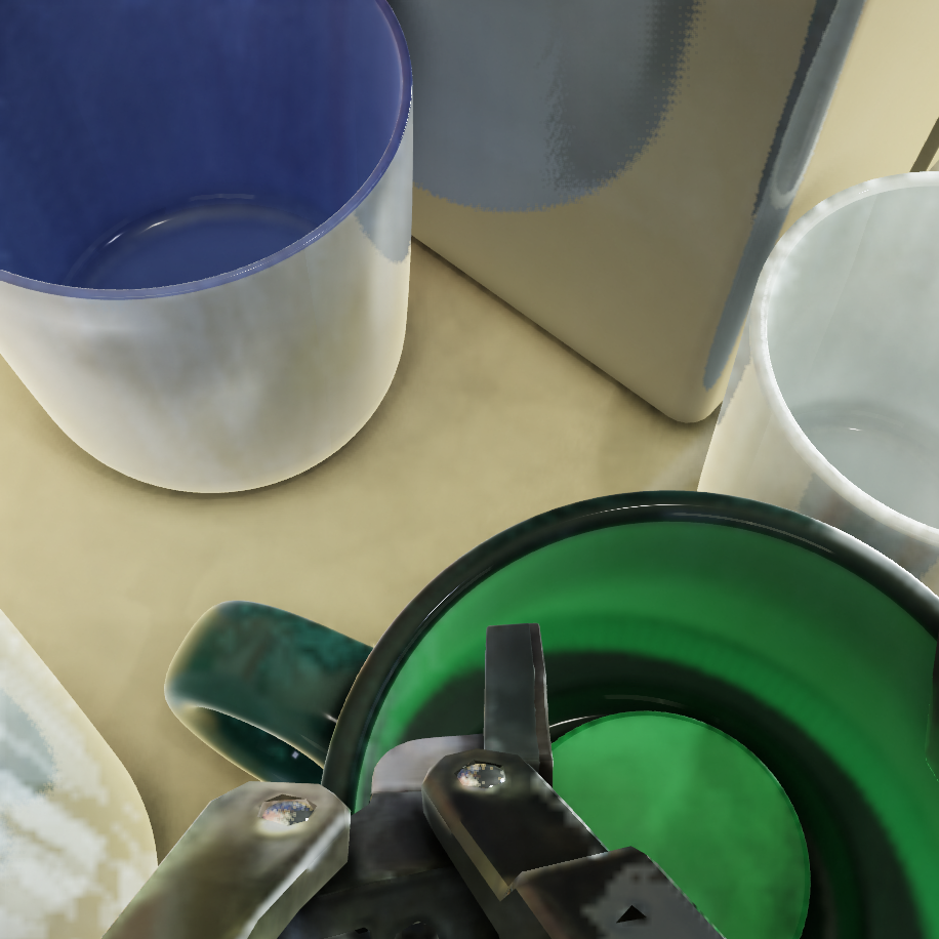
**Question:** I want to touch the point at (163, 208). How should I move, in my own frame? Use a full sentence.
**Answer:** Getting the fingertips onto the point at (163, 208) requires moving 0.113 m to the left, 0.051 m up and 0.161 m forward.

**Question:** Is the point at (832, 158) found on the right side of the jaws from the camera's view? Answer yes or no.
**Answer:** Yes

**Question:** How much approach distance remains between the fingertips and the point at (832, 158)? Use a full sentence.
**Answer:** Measured along the approach axis, the fingertips are short of the point at (832, 158) by 0.075 m.

**Question:** Which one, up or down in the camera frame, makes the tool point straight at the point at (832, 158)? Use a full sentence.
**Answer:** From the wrist cam's viewpoint, getting the tool on the point at (832, 158) means going up.

